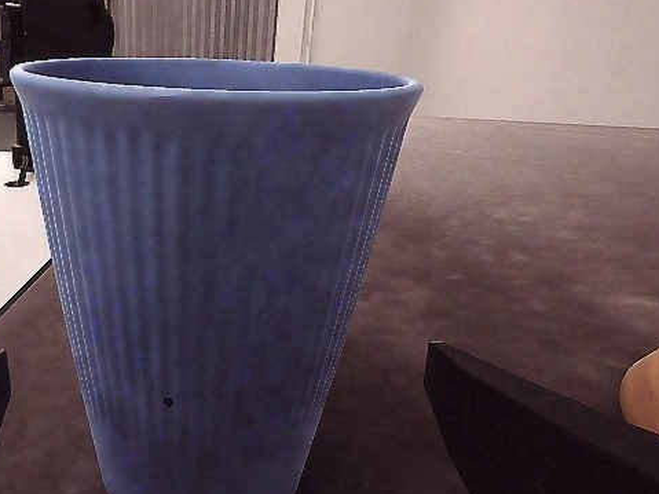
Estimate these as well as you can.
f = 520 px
Between the blue cup @ (x=209, y=409) and the spot at pixel (x=652, y=190), which is at greater depth? Answer: the spot at pixel (x=652, y=190)
Does the spot at pixel (x=622, y=4) lie farther from the camera than the spot at pixel (x=257, y=98)? Answer: yes
How much further away from here is the spot at pixel (x=51, y=350) than the spot at pixel (x=57, y=153)? Answer: approximately 99 mm
Please tell me the depth of the spot at pixel (x=392, y=487) as seen from the camera. Answer: approximately 153 mm
What distance is the spot at pixel (x=161, y=176) from the camera at? Answer: approximately 76 mm
